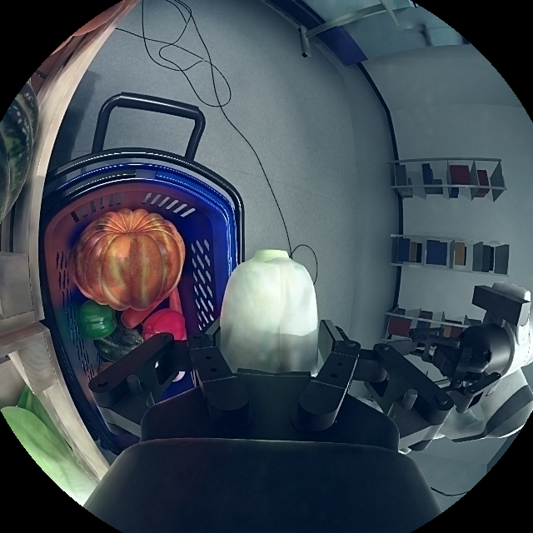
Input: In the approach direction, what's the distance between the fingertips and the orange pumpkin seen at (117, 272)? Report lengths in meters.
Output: approximately 0.074 m
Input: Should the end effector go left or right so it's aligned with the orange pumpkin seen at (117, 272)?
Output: left
